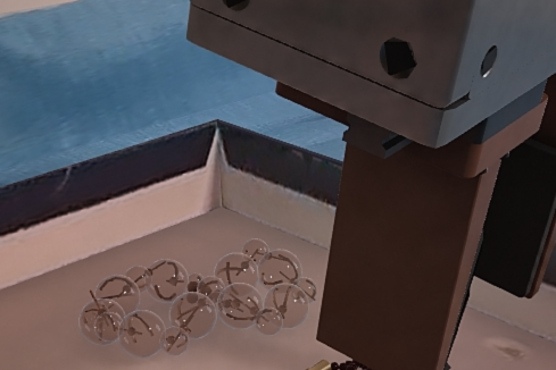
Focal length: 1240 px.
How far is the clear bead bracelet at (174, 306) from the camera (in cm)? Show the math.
Actual size ≈ 6.2 cm
Endpoints: (79, 328), (306, 277)
Size in pixels = √((306 - 79)² + (328 - 277)²) = 233 px
Depth = focal length × actual size / size in pixels = 1240 × 6.2 / 233 = 33.0 cm
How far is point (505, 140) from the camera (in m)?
0.196
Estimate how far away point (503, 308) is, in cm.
33.4
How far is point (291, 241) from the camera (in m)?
0.385
